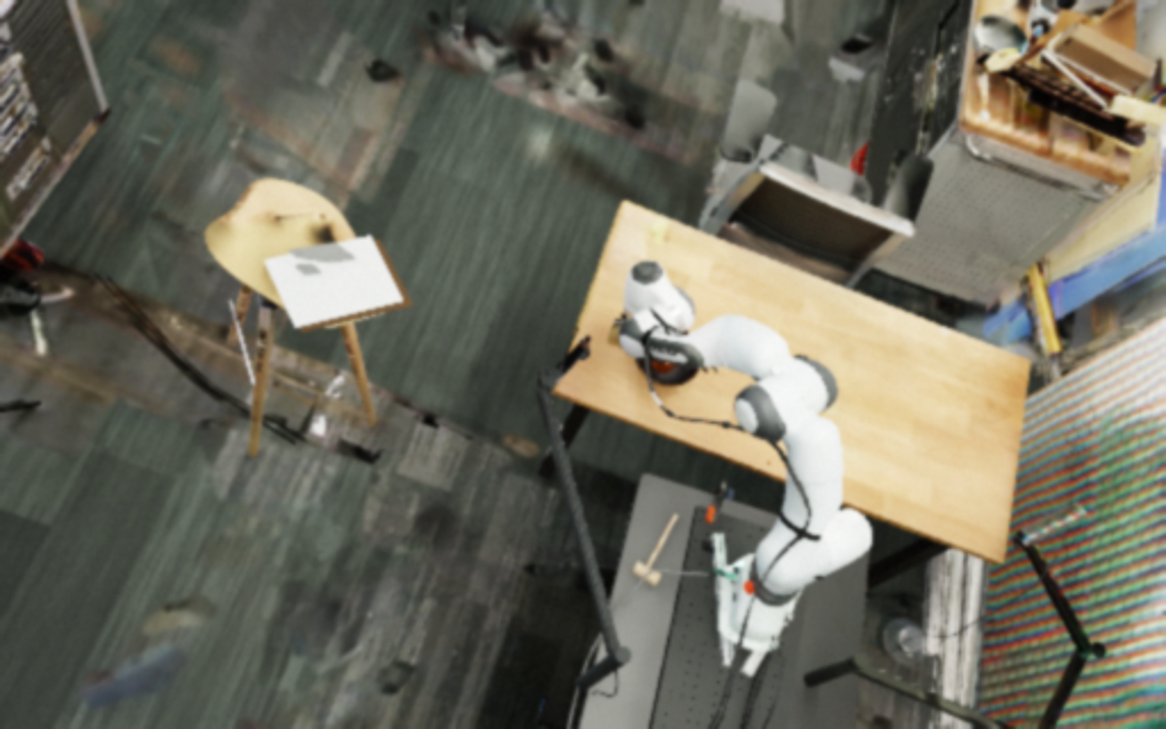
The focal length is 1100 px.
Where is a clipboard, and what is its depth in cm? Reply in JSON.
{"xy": [363, 292], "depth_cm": 262.0}
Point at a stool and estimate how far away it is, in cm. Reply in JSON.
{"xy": [263, 208], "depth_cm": 268.1}
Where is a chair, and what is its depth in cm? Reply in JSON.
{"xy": [773, 176], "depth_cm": 270.5}
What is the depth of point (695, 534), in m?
2.628
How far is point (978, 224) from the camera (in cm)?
342.0
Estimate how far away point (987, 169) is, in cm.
320.0
